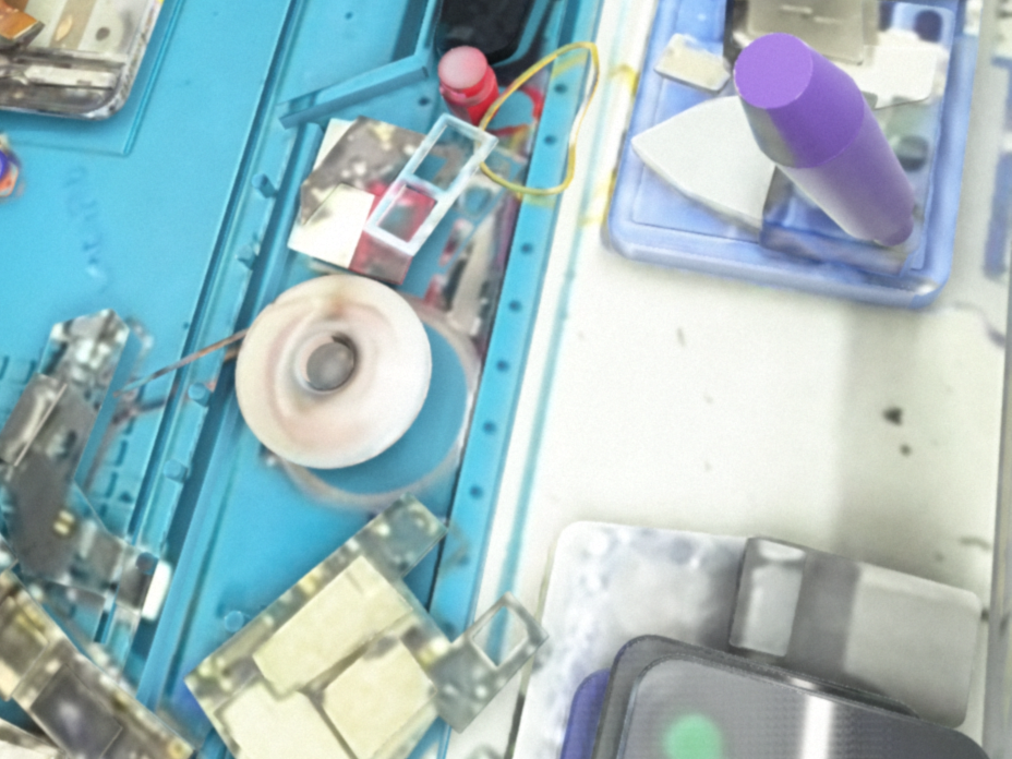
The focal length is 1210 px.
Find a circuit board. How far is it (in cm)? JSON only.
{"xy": [302, 739], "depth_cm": 25.5}
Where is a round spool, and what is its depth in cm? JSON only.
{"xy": [349, 350], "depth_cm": 28.7}
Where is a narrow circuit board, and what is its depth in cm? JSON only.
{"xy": [94, 730], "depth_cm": 26.6}
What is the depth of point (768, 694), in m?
0.22
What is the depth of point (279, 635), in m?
0.26
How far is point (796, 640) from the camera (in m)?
0.25
